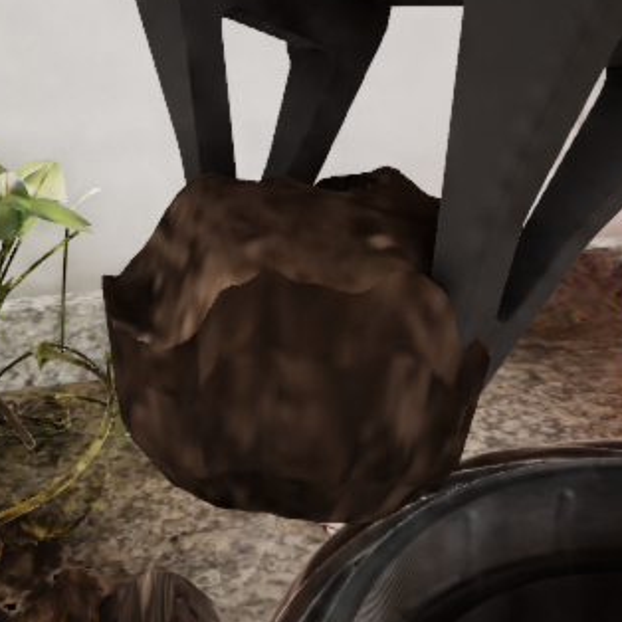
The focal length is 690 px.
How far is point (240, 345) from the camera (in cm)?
10.9
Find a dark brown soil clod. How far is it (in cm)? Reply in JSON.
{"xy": [238, 327], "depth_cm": 10.8}
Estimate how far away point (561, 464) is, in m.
0.186
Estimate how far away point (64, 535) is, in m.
0.398
